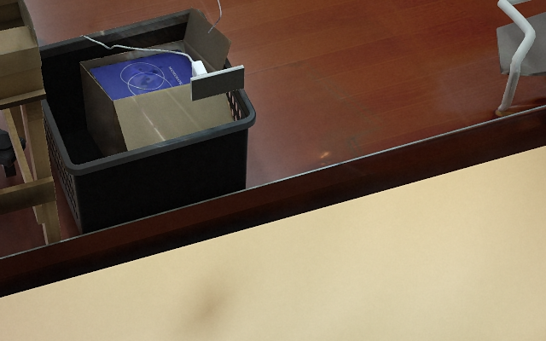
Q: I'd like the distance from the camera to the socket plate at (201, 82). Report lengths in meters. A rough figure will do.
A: 3.2 m, roughly.
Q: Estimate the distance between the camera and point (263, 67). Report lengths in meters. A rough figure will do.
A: It's about 4.0 m away.
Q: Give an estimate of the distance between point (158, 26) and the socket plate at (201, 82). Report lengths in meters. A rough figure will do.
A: They're about 0.5 m apart.
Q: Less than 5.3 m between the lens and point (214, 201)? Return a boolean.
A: True
